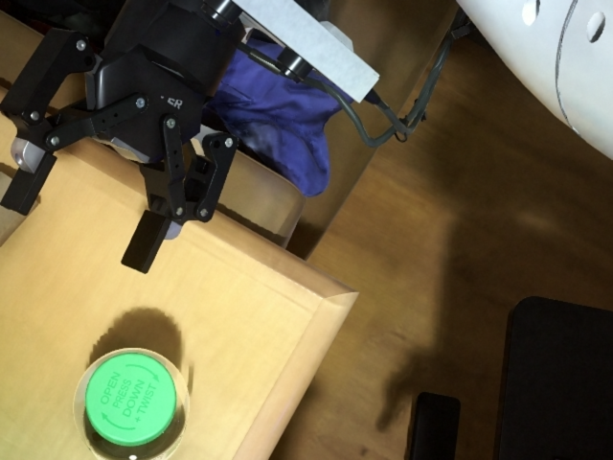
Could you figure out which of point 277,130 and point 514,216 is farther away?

I'd go with point 514,216.

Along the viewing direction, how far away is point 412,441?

Its depth is about 1.57 m.

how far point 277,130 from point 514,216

My estimate is 0.76 m.

